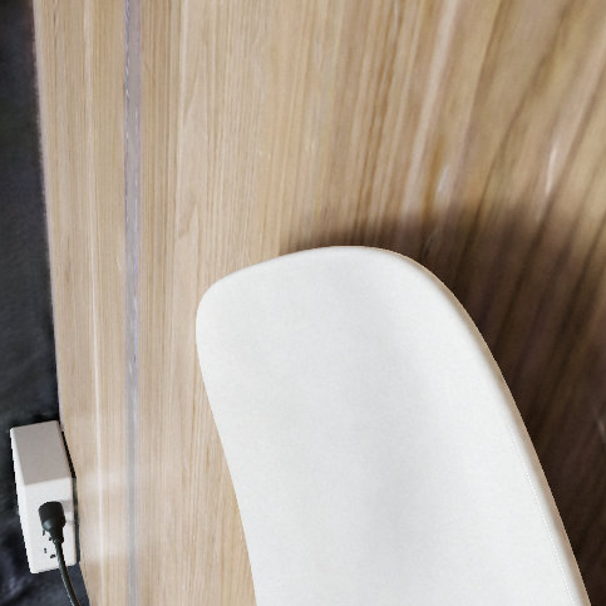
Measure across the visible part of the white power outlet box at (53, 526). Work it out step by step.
Real size ≈ 5.2 cm
Opposite edges: (22, 530), (80, 523)
Apparent size = √((80 - 22)² + (530 - 523)²) = 58 px
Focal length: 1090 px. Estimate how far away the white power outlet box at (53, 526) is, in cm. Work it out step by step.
Depth = focal length × real size / apparent size = 1090 × 5.2 / 58 = 97.7 cm
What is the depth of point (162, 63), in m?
0.438
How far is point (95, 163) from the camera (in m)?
0.617
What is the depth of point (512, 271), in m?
0.213
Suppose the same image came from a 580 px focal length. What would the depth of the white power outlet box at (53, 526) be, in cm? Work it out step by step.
Depth = focal length × real size / apparent size = 580 × 5.2 / 58 = 52.0 cm
